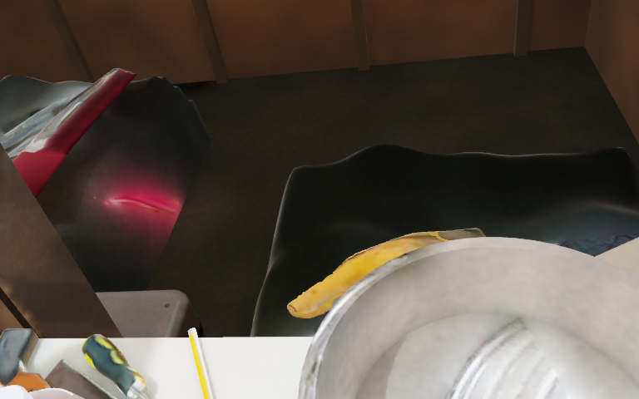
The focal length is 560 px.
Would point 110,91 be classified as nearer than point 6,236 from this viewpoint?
No

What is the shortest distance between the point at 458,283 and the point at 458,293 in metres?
0.014

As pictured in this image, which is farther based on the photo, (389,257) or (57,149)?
(57,149)

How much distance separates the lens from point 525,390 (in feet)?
1.893

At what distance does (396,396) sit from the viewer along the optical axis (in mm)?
594

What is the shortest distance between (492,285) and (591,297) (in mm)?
100

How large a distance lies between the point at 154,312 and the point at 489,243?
90.8 centimetres

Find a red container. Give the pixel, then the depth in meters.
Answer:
(56, 146), 1.533 meters

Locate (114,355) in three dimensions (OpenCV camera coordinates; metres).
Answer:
(-0.248, 0.189, 0.681)

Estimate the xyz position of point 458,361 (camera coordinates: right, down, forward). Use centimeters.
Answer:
(15.2, 17.7, 61.4)

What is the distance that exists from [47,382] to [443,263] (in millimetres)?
500

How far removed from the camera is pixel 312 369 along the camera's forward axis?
529 millimetres

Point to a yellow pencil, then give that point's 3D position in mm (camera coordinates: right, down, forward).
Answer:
(205, 381), at (-134, 214, 660)

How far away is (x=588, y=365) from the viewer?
587 millimetres

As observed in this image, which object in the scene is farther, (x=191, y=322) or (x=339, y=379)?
(x=191, y=322)

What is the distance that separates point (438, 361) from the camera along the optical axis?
618 millimetres

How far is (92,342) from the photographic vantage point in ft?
2.280

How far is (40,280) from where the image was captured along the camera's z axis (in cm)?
93.8

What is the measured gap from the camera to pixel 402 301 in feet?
2.061
